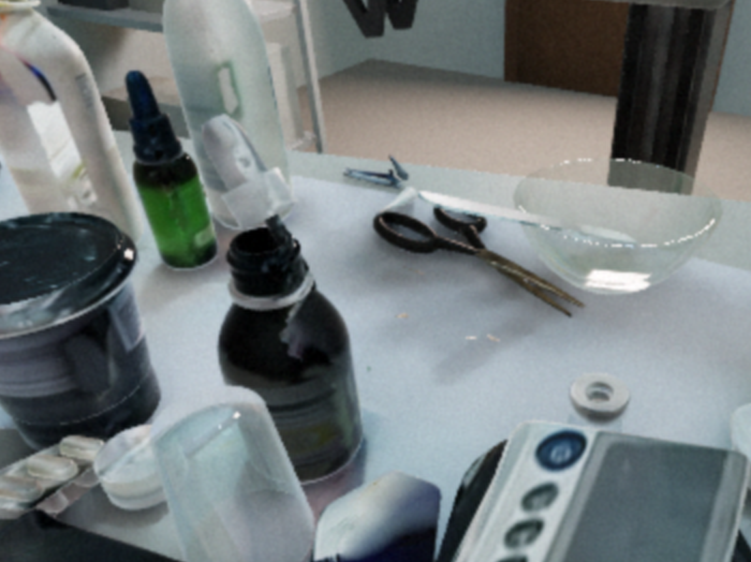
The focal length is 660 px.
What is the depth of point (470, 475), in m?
0.227
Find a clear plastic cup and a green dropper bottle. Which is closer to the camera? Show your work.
Clear plastic cup: at (219, 479), depth ~ 20.9 cm
Green dropper bottle: at (170, 222), depth ~ 39.2 cm
Depths: 20.9 < 39.2
Closer to the camera: clear plastic cup
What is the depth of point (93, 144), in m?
0.391
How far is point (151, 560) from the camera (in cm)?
23.1
